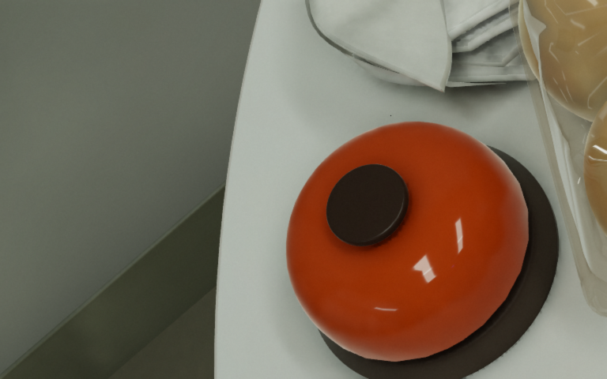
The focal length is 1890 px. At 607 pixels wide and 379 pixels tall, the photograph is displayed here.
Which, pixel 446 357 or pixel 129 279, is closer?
pixel 446 357

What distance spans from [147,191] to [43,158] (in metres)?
0.10

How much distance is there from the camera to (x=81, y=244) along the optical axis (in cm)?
139.0

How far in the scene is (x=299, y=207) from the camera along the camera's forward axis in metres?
0.51

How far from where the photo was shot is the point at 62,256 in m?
1.39

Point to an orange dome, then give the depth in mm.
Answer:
(447, 296), 480 mm

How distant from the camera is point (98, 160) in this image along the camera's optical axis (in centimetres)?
134.1

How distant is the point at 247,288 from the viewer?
0.55m

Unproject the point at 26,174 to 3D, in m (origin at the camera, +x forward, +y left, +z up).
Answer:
(1.317, 0.193, 0.010)

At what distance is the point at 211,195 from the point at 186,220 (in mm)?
27

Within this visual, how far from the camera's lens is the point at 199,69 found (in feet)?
4.36

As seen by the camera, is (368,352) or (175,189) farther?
(175,189)

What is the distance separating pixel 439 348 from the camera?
49.2 centimetres

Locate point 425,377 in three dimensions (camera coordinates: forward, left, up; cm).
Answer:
(50.3, -3.2, -5.0)

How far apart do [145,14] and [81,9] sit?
49 mm

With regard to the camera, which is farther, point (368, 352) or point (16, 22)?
point (16, 22)

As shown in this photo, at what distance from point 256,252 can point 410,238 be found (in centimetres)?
8.1

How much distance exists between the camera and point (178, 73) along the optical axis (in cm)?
132.3
